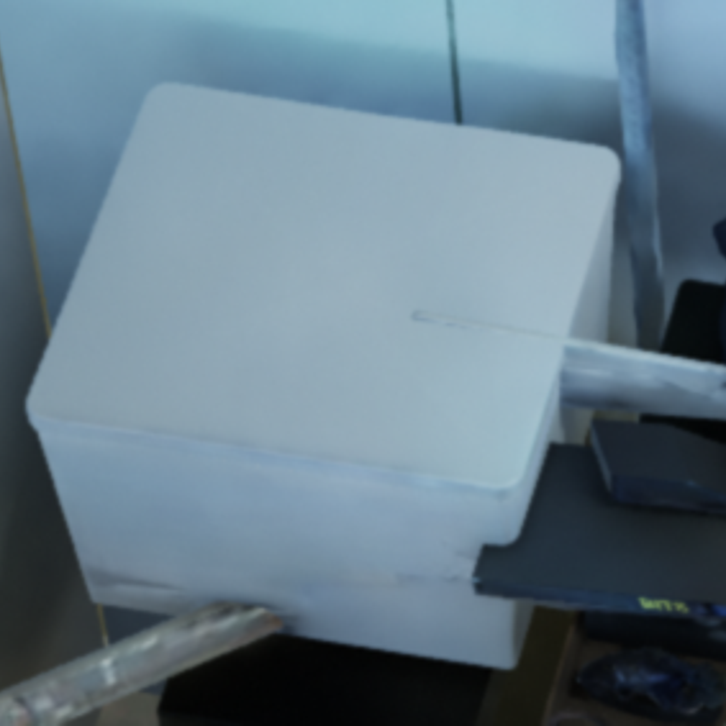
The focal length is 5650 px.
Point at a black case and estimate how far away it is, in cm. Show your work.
Pixel: (717, 550)
Edge pixels: (684, 656), (720, 444)
Size in the image = √((720 − 684)² + (656 − 444)²) = 215 px
Physical size ≈ 17.4 cm
Depth = focal length × physical size ÷ size in the image = 5650 × 17.4 ÷ 215 = 457.3 cm
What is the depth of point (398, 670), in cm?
465.2
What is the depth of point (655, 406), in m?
4.537
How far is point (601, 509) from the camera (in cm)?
449.6
